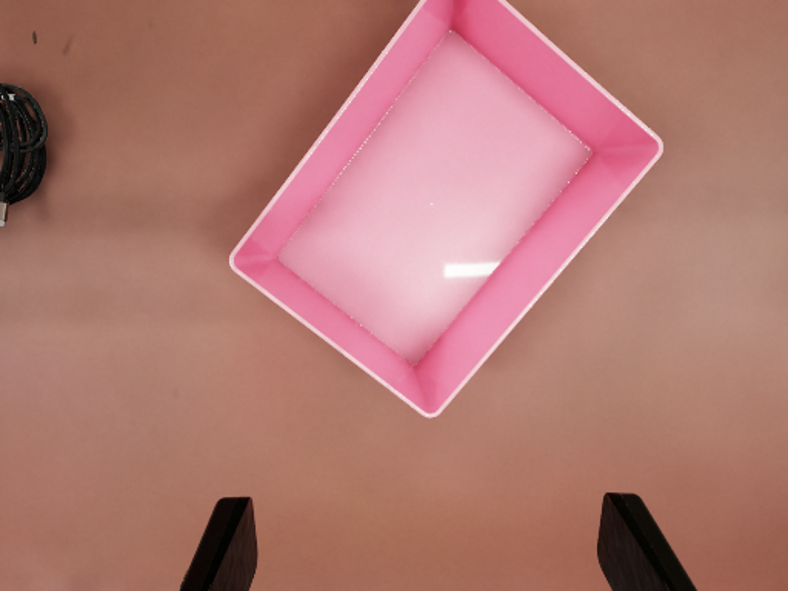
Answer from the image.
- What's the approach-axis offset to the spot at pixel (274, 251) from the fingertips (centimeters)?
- 40.8 centimeters more.
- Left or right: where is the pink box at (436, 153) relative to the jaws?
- My answer: right.
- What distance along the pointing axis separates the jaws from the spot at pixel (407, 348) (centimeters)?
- 41.3 centimeters along the approach axis.
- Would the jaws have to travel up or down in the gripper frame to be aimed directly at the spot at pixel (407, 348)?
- The gripper should go down.
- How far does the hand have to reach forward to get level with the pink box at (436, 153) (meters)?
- 0.436 meters along the approach axis.
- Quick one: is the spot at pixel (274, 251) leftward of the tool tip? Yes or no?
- Yes.
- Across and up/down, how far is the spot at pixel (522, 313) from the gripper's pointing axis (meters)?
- Move the gripper 0.109 meters right and 0.050 meters down.
